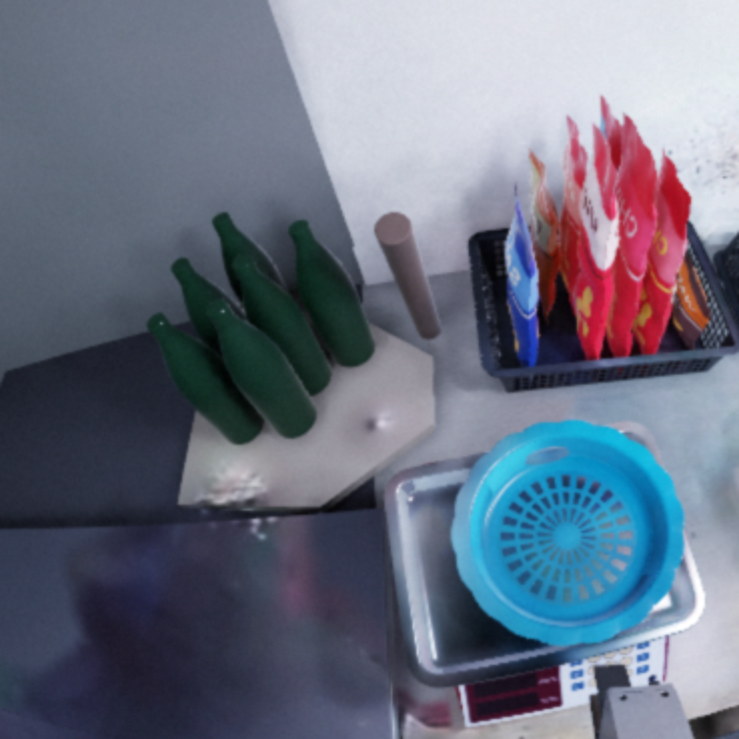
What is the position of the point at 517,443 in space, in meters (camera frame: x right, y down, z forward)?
(0.150, 0.075, 0.539)

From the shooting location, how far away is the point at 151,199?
0.839 meters

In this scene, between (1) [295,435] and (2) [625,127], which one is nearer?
(2) [625,127]

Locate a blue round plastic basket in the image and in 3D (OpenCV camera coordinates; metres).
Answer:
(553,621), at (0.168, 0.235, 0.454)

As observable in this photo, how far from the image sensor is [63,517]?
903mm

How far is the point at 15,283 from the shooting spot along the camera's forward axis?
966 millimetres

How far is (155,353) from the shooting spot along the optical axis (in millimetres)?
1070

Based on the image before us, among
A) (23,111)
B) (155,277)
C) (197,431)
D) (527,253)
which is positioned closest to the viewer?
(527,253)

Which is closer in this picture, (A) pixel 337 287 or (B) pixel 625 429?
(B) pixel 625 429

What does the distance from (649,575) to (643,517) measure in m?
0.068

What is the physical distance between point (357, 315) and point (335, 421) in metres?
0.166

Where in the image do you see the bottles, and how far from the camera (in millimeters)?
(263, 379), 713 millimeters

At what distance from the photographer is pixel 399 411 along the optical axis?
821mm

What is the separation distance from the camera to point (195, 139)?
0.754 meters

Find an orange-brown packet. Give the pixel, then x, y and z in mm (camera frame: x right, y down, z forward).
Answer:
(539,225), at (227, -198, 705)

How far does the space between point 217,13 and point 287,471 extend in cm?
65.4

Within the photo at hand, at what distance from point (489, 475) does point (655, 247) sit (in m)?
0.351

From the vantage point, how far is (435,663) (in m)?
0.471

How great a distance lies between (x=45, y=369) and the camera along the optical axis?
115.6cm

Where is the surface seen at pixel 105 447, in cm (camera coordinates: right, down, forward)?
(-50.9, 14.1, 96.7)
